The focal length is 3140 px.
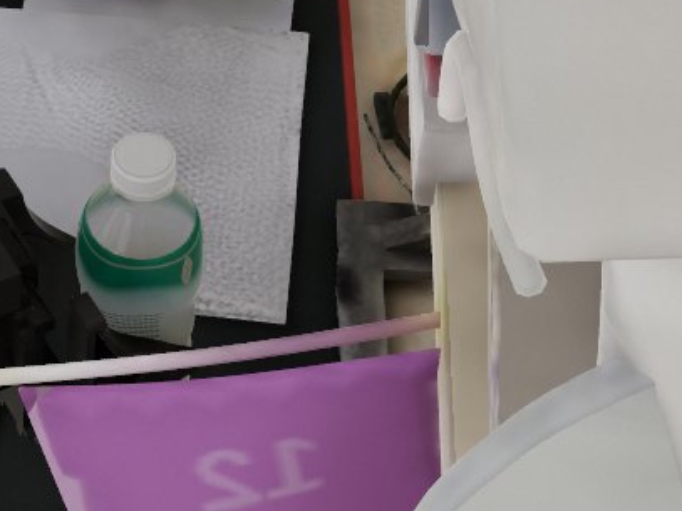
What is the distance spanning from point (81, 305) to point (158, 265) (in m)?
0.05

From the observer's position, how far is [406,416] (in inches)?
41.98

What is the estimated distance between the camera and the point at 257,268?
1699 millimetres

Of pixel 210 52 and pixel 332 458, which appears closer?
pixel 332 458

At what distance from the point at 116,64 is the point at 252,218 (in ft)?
0.44

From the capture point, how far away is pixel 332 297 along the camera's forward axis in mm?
1693

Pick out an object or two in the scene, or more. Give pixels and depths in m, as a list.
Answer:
- tea bottle [156,242]: 1.471 m

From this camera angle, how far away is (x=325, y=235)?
1.72m

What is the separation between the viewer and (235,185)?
1735 millimetres

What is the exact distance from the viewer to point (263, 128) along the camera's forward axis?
5.785 feet

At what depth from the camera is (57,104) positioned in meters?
1.76

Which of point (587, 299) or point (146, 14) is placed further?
point (146, 14)

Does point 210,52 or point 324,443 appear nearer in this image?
point 324,443

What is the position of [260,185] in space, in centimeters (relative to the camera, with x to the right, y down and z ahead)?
(-4.5, -3.9, 173.6)

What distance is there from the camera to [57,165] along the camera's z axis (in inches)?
68.31

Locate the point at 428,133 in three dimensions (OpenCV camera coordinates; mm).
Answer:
(29, -41, 1060)

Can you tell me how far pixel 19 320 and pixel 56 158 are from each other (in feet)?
1.00

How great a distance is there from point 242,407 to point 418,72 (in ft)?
0.44
